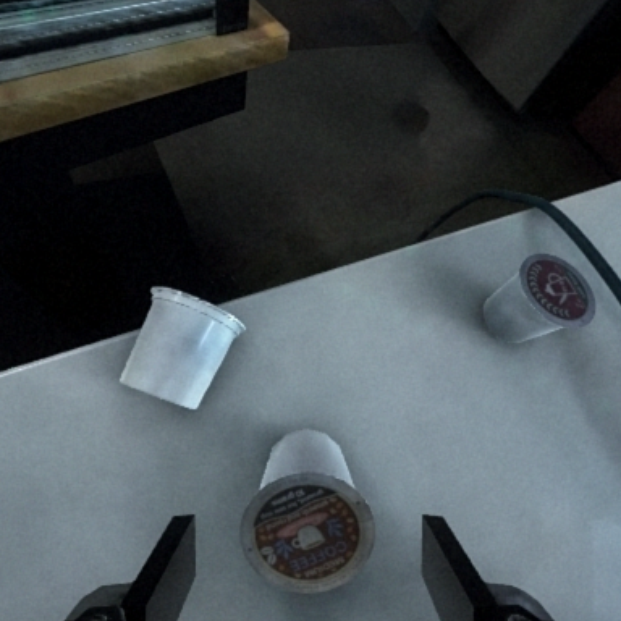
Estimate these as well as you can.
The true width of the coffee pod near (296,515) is 48 millimeters.
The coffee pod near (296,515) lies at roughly 132 millimeters from the camera.
